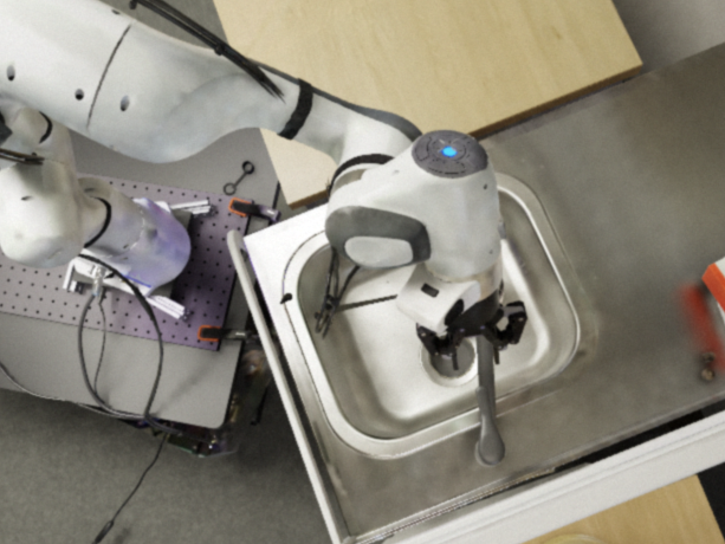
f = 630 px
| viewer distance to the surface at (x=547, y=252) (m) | 1.01 |
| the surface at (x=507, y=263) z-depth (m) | 1.17 |
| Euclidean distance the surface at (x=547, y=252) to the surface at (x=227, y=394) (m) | 0.65 |
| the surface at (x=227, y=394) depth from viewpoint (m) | 1.21 |
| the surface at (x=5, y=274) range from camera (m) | 1.35 |
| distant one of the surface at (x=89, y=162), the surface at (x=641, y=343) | surface at (x=89, y=162) |
